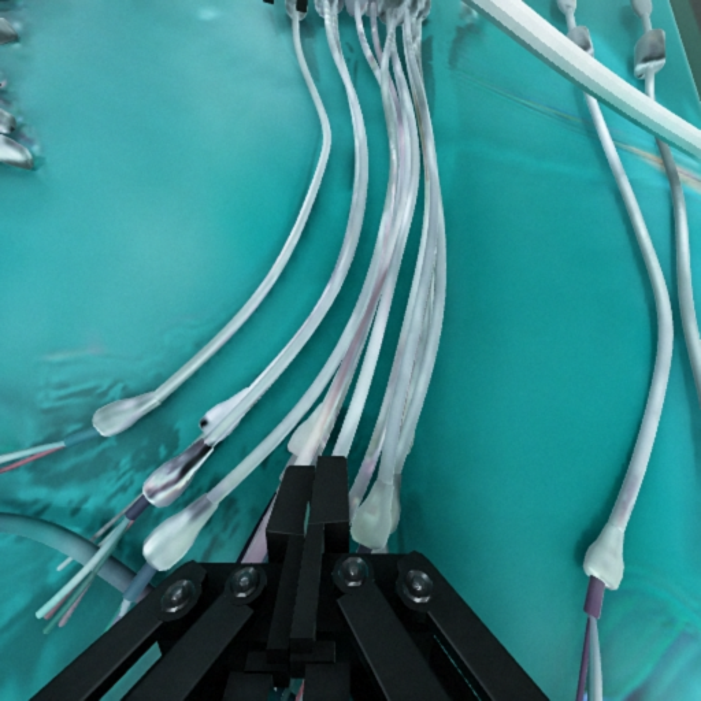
<question>How far does the hand need to go straight ahead to be even with the white flexible cord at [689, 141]? Measure in centimetres. No need to be exact. Number only.</question>
<answer>10</answer>
<question>In the gripper's own coordinates, how far up or down is the white flexible cord from its approach axis? Measure in centimetres. No need to be exact.</question>
<answer>up: 10</answer>
<question>Which is closer to the end-of-arm tool, the point at [3, 156] or the point at [440, 308]?</question>
<answer>point at [440, 308]</answer>
<question>How far is the fingertip position from the point at [555, 54]? Measure in centimetres. No need to be exact. Number only.</question>
<answer>18</answer>
<question>What's the sideways correction so the jaws line up with the white flexible cord? Measure in centimetres. No need to be exact.</question>
<answer>right: 17</answer>
